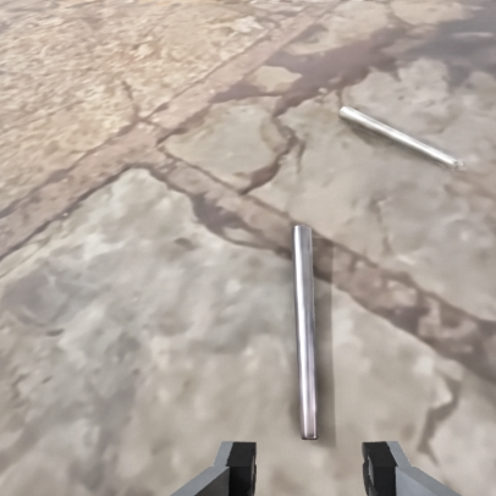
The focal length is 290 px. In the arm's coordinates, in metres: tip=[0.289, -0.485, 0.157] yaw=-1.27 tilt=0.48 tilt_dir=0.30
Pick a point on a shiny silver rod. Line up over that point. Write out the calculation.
Shiny silver rod: at (304, 376)
Spot straight below the gripper: (302, 445)
Gap right in the picture: about 0.002 m
Gap up in the picture: about 0.036 m
Picture right, in the arm's axes = (cos(yaw), sin(yaw)) = (cos(-1.27), sin(-1.27)) = (0.296, -0.955)
Picture up, in the arm's axes = (-sin(yaw), cos(yaw)) = (0.955, 0.296)
Move = gap right * picture right + gap up * picture up = 0.002 * (0.296, -0.955) + 0.036 * (0.955, 0.296) = (0.035, 0.009) m
Target = tip + move = (0.289, -0.485) + (0.035, 0.009) = (0.324, -0.476) m
Length of the move = sqrt(0.035^2 + 0.009^2) = 0.036 m
Lined up to begin with (within 0.02 m)? 0.036 >= 0.02, so no
